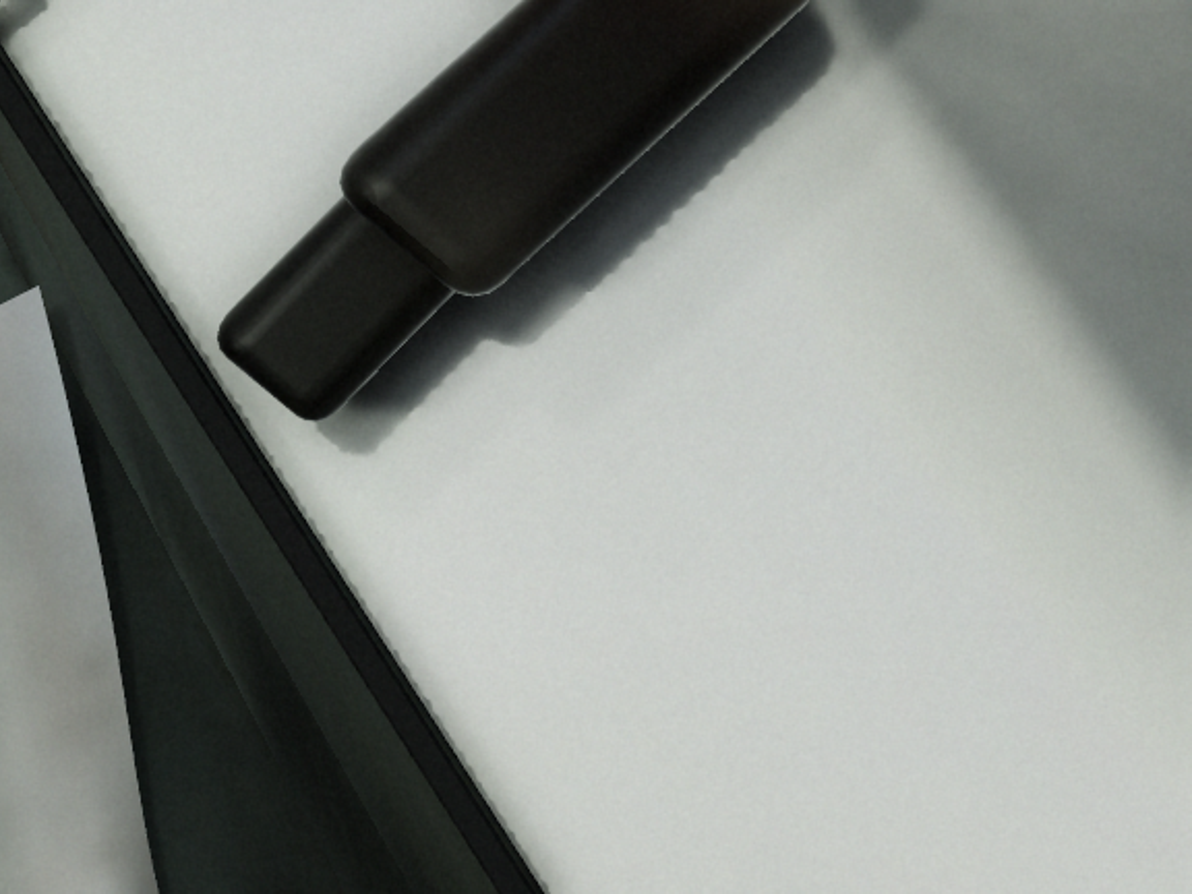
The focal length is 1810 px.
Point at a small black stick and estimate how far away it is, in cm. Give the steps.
Pixel: (336, 319)
Endpoints: (428, 82), (562, 228)
Apparent size = sqrt((562 - 428)^2 + (228 - 82)^2) = 198 px
Physical size ≈ 1.9 cm
Distance = focal length * physical size / apparent size = 1810 * 1.9 / 198 = 17.4 cm
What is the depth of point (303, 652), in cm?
17.4
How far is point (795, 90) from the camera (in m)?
0.184
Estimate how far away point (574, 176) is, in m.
0.165
